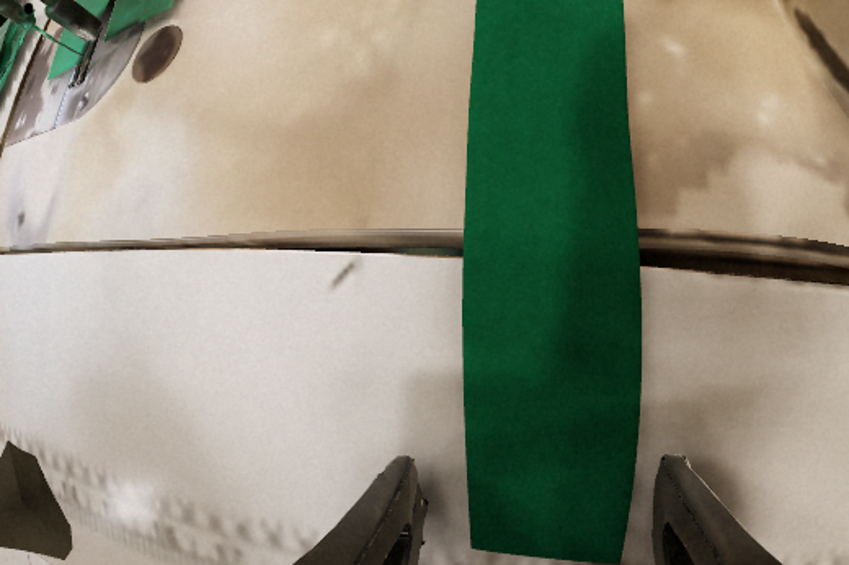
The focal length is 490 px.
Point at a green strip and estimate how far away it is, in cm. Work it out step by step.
Position in the image: (580, 206)
Opposite edges: (463, 224), (636, 224)
Size in pixels = 636 - 463 = 173 px
Real size ≈ 3.9 cm
Depth = focal length × real size / size in pixels = 490 × 3.9 / 173 = 11.0 cm
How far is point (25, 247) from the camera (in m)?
0.129
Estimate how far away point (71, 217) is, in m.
0.126
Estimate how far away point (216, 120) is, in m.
0.122
